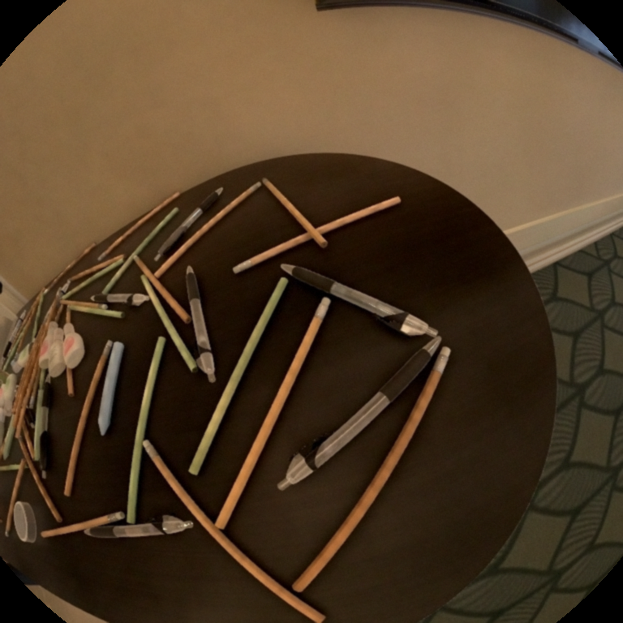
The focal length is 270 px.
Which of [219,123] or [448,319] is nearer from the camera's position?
[448,319]

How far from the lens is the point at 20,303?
0.424 m

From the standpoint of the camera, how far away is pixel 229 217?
0.321 m

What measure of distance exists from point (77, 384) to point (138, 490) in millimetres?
169

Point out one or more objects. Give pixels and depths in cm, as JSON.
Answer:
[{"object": "white bottle", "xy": [53, 357], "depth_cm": 24.3}, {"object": "green pencil", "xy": [156, 362], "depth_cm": 21.7}, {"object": "writing utensil", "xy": [445, 351], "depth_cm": 16.6}, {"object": "pen", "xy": [203, 357], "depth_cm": 20.2}]

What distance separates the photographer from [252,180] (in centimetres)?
36.6

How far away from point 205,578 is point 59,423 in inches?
10.06

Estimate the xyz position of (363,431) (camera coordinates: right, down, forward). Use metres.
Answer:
(0.033, 0.076, 0.158)

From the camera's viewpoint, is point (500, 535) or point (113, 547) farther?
point (113, 547)

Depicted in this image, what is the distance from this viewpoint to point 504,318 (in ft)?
0.567

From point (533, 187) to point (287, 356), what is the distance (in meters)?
0.917

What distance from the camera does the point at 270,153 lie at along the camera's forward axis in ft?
1.357

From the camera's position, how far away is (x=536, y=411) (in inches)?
5.16

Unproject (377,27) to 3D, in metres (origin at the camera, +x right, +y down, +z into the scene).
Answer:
(0.105, -0.452, 0.255)

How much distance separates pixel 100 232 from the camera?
0.413 metres

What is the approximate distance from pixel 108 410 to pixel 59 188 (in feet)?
1.407

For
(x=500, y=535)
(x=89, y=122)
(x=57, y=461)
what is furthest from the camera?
(x=89, y=122)

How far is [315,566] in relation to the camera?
110mm
